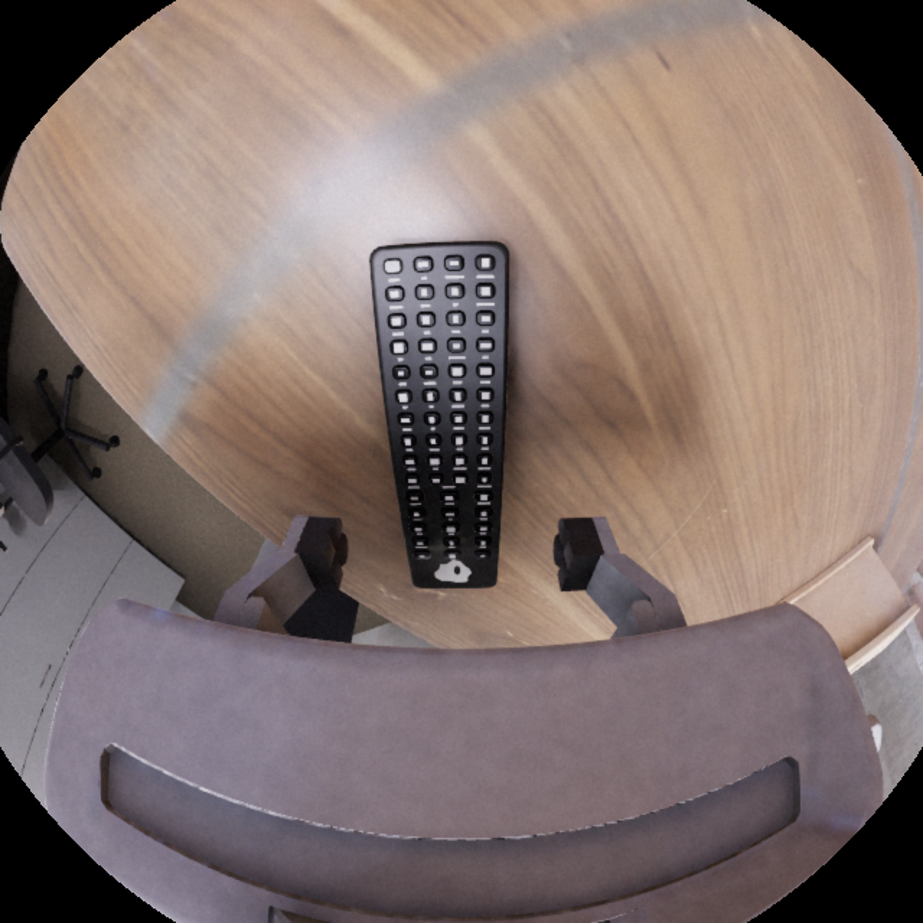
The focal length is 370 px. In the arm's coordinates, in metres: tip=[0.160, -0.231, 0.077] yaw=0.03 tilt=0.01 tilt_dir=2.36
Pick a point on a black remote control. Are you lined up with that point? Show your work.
Black remote control: at (444, 316)
Where the gripper would land: (452, 463)
Error right in the picture ≈ -0.002 m
Error up in the picture ≈ 0.057 m
Picture right, in the arm's axes = (cos(yaw), sin(yaw)) = (cos(0.03), sin(0.03)) = (1.000, 0.030)
Picture up, in the arm's axes = (-sin(yaw), cos(yaw)) = (-0.030, 1.000)
Move = error right × picture right + error up × picture up = -0.002 × (1.000, 0.030) + 0.057 × (-0.030, 1.000) = (-0.004, 0.057) m
Goal = tip + move = (0.160, -0.231) + (-0.004, 0.057) = (0.156, -0.174) m
Length of the move = √((-0.004)² + 0.057²) = 0.057 m
Lined up (within 0.02 m)? 0.057 ≥ 0.02, so no
